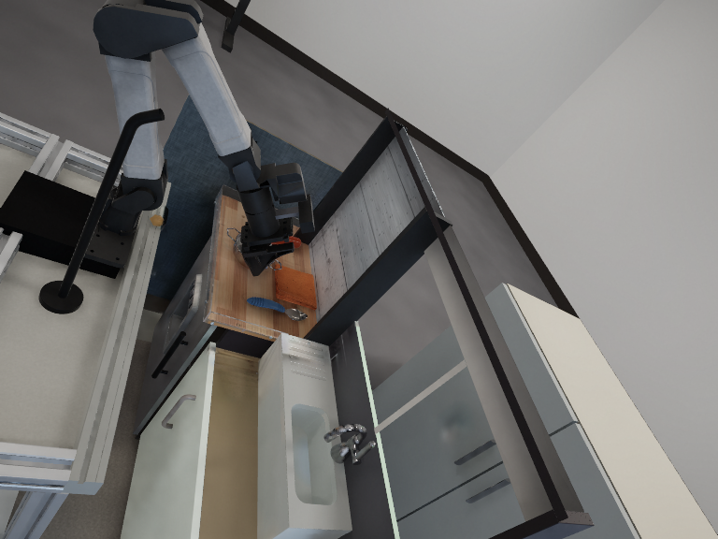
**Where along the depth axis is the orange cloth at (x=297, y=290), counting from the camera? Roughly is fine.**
It's about 1.01 meters away.

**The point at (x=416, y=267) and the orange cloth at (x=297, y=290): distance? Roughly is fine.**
Looks like 1.72 meters.

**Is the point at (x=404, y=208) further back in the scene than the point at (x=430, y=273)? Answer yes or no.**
no

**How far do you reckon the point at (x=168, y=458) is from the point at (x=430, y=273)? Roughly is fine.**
About 2.05 meters.

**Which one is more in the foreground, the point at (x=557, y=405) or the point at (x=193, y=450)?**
The point at (x=193, y=450).

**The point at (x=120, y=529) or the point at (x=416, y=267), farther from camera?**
The point at (x=416, y=267), I'd say.

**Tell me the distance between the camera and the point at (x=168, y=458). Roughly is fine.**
Roughly 0.85 meters.

